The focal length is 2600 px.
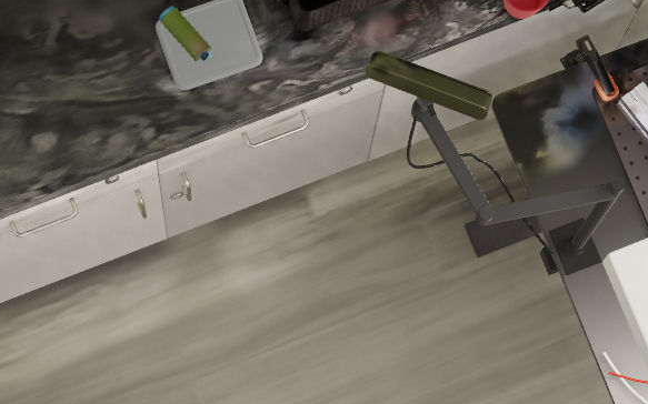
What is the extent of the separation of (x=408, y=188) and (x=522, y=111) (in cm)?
84.1

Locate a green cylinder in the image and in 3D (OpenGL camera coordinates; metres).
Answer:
(178,26), at (-0.227, 0.274, -4.056)

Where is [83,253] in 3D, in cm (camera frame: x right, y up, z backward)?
(-42.7, -9.2, -463.4)

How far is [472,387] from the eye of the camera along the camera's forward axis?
4883mm

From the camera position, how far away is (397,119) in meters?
4.579

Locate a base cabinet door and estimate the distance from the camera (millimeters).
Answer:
(30,271), 4599 millimeters

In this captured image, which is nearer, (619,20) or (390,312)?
(619,20)

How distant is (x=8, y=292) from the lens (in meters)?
4.701

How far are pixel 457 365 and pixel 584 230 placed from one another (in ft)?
3.303

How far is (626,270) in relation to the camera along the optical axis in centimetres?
257.5

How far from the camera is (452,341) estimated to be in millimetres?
4900

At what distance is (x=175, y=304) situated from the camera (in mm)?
4896

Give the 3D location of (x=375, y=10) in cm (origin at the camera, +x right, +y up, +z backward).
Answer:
(8.1, 30.3, -411.8)

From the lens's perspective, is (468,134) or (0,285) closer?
(0,285)

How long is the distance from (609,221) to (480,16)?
383 mm

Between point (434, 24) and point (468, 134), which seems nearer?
point (434, 24)

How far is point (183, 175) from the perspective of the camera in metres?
4.308

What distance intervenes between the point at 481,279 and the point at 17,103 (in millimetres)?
1196

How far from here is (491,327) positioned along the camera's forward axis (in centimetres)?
490.7
